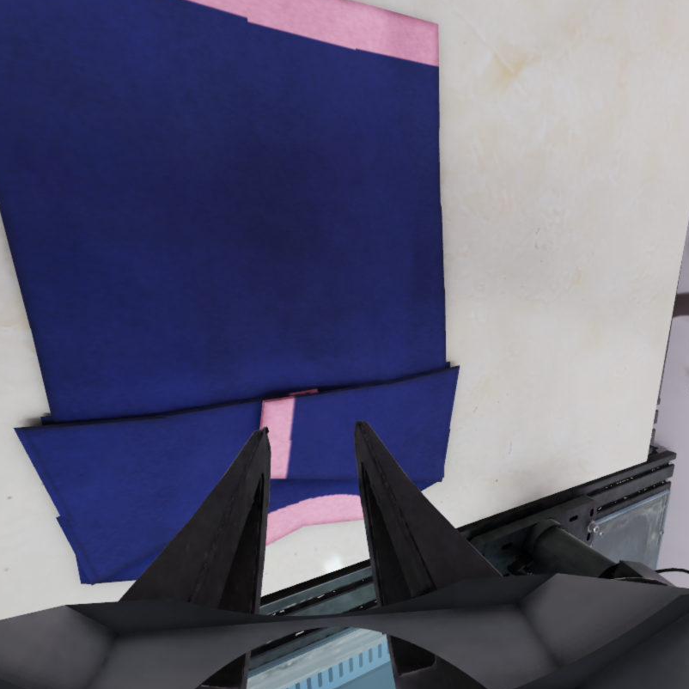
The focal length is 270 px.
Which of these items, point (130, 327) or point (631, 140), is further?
point (631, 140)

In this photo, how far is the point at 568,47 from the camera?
28.6 centimetres

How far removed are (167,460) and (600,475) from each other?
0.52 m

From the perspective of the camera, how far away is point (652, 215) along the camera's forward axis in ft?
1.21

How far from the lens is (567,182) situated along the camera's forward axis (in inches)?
11.94

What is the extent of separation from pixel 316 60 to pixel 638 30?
1.173 ft

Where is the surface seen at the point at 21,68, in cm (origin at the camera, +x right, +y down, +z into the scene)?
(-16.4, -13.7, 12.7)

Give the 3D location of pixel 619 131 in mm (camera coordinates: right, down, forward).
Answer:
(278, -216, 328)

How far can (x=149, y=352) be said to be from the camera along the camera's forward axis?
155 millimetres

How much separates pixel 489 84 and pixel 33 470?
43.9 cm

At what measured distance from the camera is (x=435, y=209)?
9.26 inches

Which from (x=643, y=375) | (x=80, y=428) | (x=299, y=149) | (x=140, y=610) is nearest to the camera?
(x=140, y=610)

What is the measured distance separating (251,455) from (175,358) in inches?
4.77

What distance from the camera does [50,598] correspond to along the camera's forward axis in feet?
0.47

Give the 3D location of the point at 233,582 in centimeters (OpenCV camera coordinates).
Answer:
(-3.3, 6.9, 6.8)

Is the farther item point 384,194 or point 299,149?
point 384,194

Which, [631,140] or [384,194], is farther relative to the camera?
[631,140]

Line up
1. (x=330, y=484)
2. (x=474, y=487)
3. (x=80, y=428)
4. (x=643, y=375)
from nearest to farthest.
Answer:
(x=80, y=428), (x=330, y=484), (x=474, y=487), (x=643, y=375)

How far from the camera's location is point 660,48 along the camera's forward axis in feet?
1.12

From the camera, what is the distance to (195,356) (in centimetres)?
16.6

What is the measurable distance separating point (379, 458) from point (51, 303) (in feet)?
0.64

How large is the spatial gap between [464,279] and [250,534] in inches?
10.10

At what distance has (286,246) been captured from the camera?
0.19m
